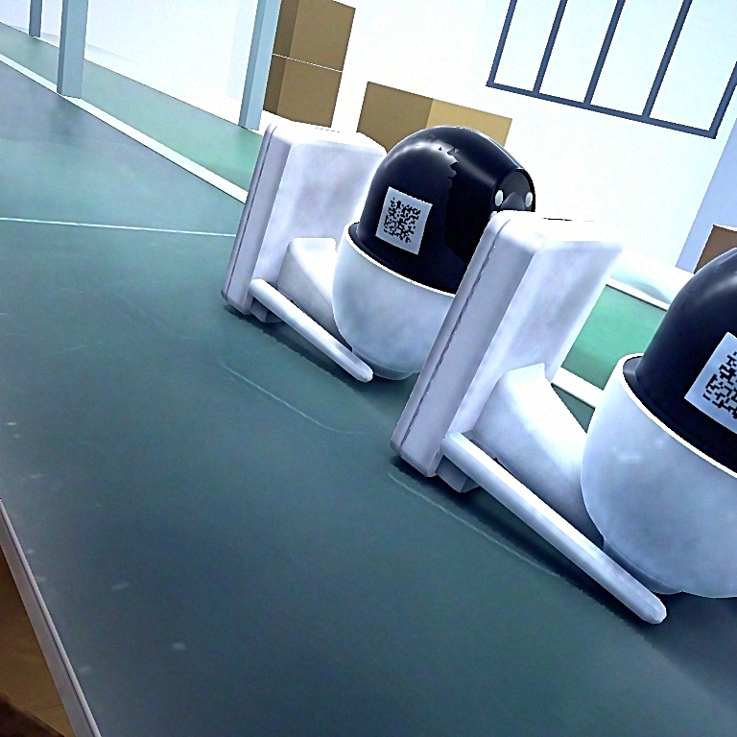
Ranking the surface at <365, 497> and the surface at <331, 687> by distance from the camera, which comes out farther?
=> The more distant is the surface at <365, 497>.
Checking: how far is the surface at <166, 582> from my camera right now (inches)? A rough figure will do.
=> Its depth is about 10 in.
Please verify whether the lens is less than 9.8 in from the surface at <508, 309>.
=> no
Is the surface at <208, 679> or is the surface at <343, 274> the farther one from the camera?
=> the surface at <343, 274>
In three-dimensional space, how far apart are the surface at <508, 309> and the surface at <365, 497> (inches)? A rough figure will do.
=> About 5 in.
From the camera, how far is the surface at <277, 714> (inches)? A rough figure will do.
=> Approximately 9 in.
